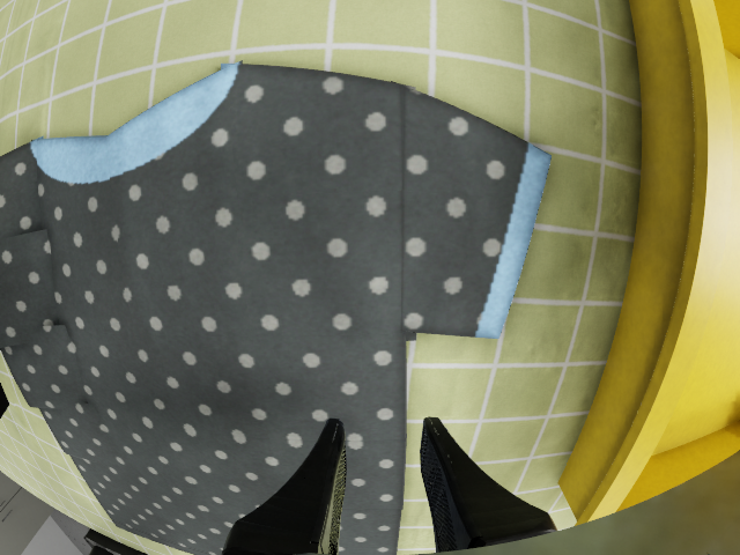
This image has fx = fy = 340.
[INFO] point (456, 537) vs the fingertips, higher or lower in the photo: Lower.
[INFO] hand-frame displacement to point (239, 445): 0.088 m left, then 0.055 m down, then 0.040 m forward.
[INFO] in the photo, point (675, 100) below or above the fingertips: Above.
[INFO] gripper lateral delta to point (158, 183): 0.111 m left.
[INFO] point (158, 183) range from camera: 0.144 m.
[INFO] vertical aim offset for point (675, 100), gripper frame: 0.153 m up.
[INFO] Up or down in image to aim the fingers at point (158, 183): Up.
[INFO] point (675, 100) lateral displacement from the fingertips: 0.144 m right.
